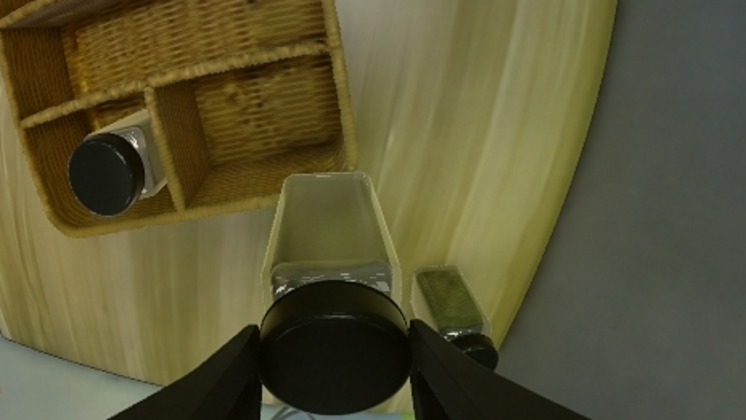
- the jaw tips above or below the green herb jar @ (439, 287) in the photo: below
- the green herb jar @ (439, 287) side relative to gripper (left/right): right
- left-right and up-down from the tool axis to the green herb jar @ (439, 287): 3.4 inches to the right, then 4.0 inches down
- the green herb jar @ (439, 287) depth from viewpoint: 12.0 inches
